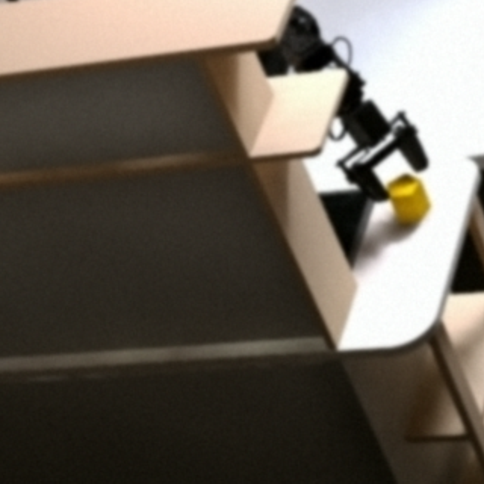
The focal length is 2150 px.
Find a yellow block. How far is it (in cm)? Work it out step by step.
Pixel: (416, 204)
Edge pixels: (400, 176), (418, 222)
Apparent size = √((418 - 400)² + (222 - 176)²) = 49 px
Physical size ≈ 5.3 cm
Depth = focal length · physical size / apparent size = 2150 · 5.3 / 49 = 232.6 cm
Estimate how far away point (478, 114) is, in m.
2.669
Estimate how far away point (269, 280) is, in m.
2.229
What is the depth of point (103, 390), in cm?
238.0
